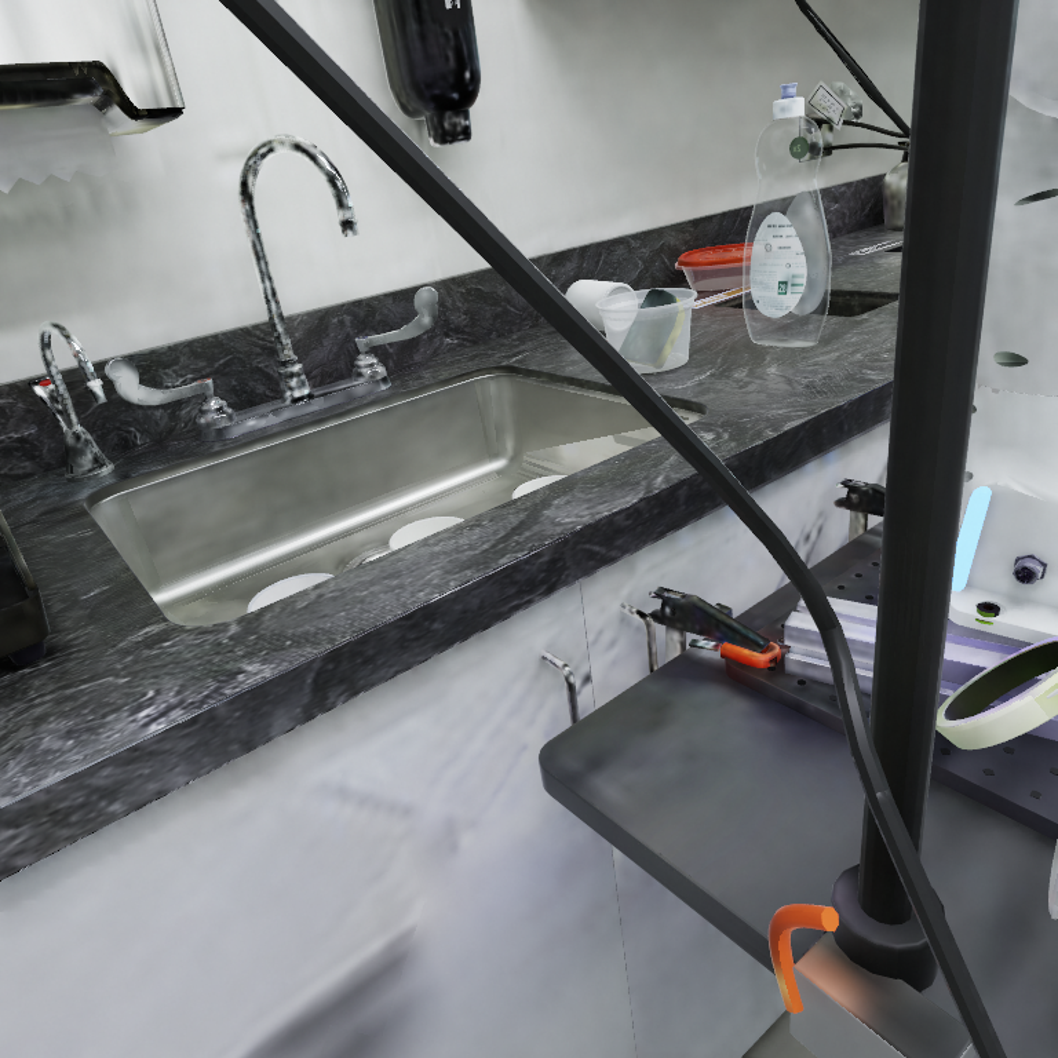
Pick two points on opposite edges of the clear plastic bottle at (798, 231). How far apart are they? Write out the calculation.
True size: about 8.8 cm
Opposite edges: (748, 229), (827, 233)
Apparent size = sqrt((827 - 748)^2 + (233 - 229)^2) = 79 px
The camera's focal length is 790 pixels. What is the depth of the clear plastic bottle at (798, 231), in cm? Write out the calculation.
Distance from the camera = focal length * true size / apparent size = 790 * 8.8 / 79 = 88.0 cm
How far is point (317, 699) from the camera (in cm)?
47.9
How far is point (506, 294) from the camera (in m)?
1.188
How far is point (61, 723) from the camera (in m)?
0.442
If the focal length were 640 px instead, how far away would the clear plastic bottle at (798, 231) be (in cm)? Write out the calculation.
Distance from the camera = focal length * true size / apparent size = 640 * 8.8 / 79 = 71.3 cm
